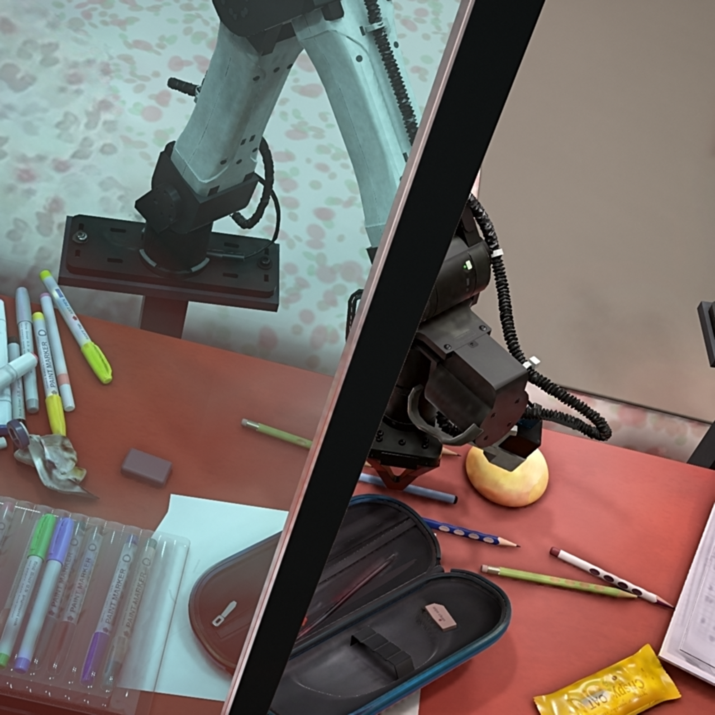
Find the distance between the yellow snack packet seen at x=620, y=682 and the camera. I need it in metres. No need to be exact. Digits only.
1.2
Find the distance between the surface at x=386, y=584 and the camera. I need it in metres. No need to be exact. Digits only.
1.2
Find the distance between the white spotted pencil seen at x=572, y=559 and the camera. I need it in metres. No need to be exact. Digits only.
1.3
